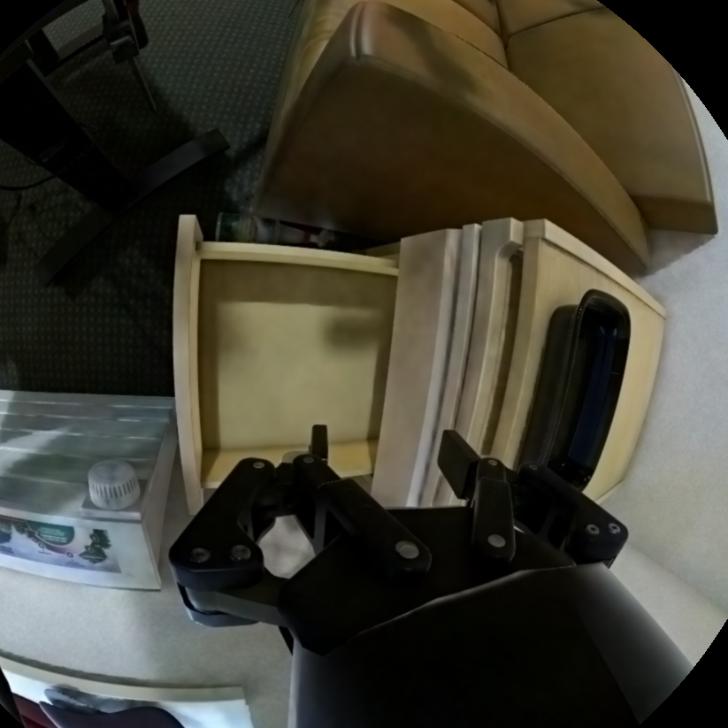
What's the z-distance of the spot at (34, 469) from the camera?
0.253 m
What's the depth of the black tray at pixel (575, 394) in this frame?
0.299 m
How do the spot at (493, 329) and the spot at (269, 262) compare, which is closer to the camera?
The spot at (493, 329)
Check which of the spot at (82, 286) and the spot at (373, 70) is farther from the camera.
The spot at (82, 286)
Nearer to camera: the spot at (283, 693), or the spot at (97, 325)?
The spot at (283, 693)
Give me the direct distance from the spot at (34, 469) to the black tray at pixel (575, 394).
0.697 m
